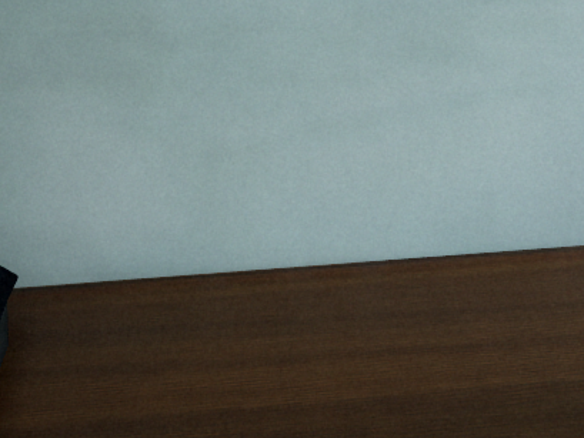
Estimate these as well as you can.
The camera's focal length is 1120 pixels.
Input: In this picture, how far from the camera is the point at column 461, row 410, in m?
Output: 0.475 m
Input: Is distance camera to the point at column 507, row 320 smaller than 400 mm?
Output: No
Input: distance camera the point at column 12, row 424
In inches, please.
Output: 19.1 in
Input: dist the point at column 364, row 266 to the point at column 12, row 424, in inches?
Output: 8.6 in
